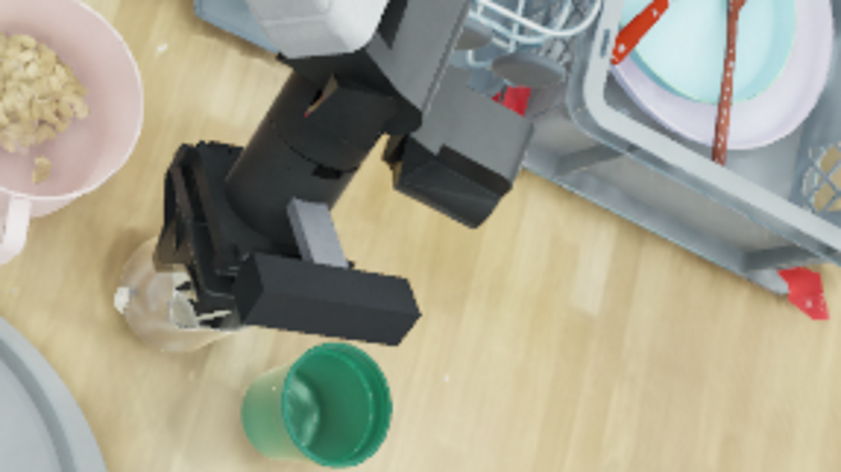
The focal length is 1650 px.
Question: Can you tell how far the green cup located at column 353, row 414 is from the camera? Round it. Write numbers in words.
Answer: One hundred four centimetres

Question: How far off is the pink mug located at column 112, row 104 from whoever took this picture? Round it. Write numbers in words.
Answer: One hundred centimetres

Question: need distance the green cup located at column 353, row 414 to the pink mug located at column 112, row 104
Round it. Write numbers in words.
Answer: Twenty-five centimetres

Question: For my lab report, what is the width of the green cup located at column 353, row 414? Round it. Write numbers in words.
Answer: Ten centimetres

